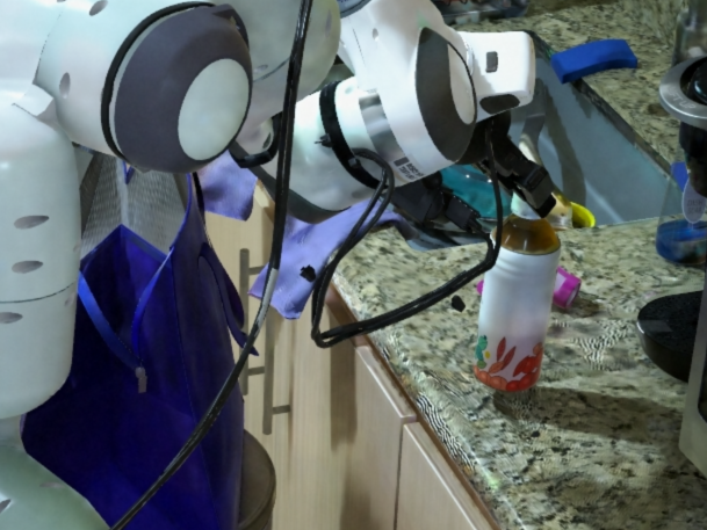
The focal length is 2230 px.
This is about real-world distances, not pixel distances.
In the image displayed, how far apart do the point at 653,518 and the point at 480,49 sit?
1.490ft

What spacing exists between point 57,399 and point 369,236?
1.487 feet

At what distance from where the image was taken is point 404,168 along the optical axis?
1755 millimetres

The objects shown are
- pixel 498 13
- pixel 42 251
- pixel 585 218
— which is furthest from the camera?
pixel 498 13

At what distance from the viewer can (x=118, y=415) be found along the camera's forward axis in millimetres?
2179

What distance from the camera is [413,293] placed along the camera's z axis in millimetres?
2308

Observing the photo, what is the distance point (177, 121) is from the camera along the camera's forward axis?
137.1 cm

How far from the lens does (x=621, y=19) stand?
9.674 ft

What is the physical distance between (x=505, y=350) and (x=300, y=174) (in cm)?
40.0

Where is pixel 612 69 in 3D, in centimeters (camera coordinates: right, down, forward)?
(32.7, -24.8, 280.9)

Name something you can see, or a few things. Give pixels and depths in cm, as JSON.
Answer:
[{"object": "white capped bottle", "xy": [506, 324], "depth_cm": 206.6}]

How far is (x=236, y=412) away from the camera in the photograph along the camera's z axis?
2203mm

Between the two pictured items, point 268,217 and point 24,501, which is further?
point 268,217

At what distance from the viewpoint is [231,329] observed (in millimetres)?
2119

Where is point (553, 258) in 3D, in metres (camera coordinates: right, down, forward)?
(0.183, -0.006, 2.039)

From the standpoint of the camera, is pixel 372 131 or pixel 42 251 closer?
pixel 42 251

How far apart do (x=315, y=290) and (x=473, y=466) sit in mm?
367

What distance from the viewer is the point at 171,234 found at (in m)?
2.317
